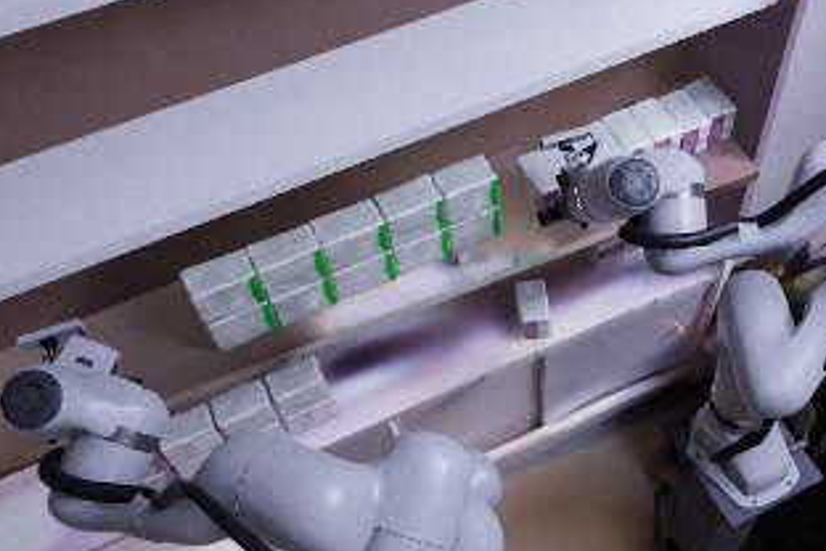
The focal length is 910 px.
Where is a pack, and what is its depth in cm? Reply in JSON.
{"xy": [538, 319], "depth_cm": 181.2}
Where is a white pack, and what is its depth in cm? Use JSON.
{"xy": [292, 388], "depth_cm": 164.7}
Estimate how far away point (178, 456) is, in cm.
161.9
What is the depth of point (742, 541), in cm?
206.5
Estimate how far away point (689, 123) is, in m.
1.631
